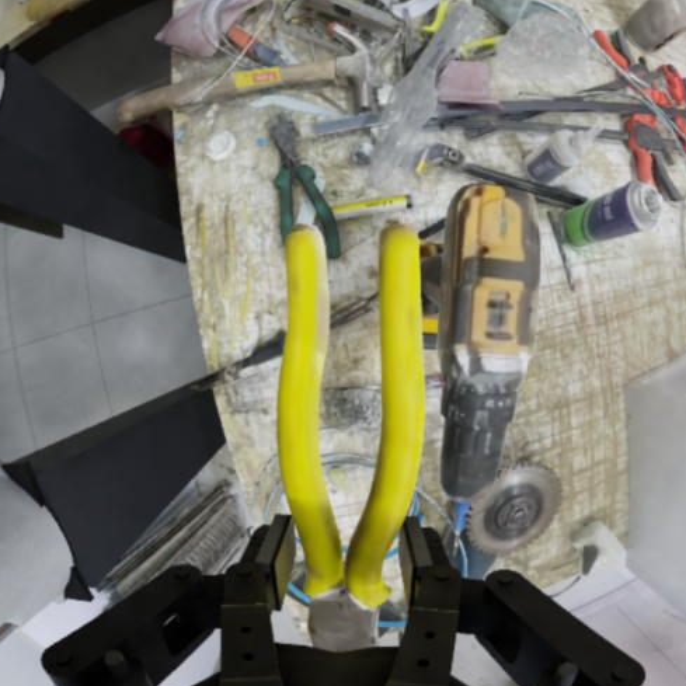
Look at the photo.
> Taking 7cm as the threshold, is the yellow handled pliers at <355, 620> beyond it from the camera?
Yes
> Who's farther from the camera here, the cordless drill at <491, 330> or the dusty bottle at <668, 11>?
The dusty bottle
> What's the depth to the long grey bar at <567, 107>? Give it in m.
0.361m
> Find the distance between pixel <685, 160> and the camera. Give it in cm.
37.3cm
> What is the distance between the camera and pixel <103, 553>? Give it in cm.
34.2cm
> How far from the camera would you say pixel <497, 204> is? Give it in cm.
19.7cm
